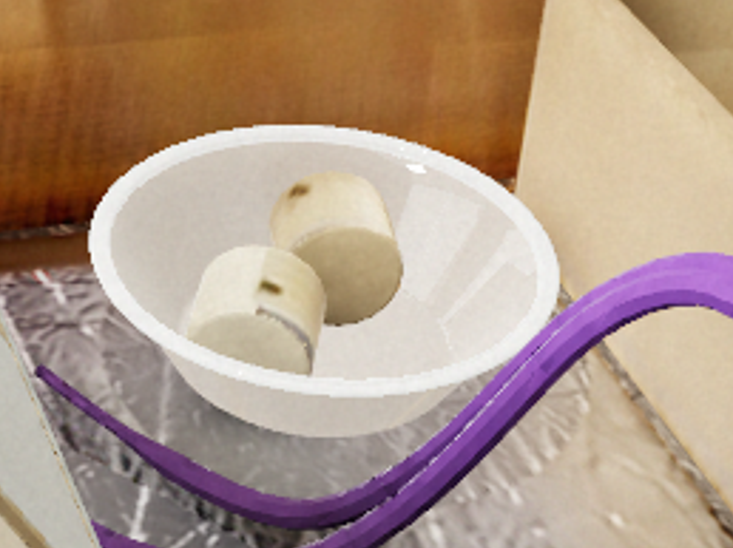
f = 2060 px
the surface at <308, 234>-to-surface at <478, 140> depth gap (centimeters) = 5
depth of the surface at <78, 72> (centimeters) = 32
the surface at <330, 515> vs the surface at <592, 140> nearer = surface at <330, 515>
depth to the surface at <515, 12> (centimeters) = 35
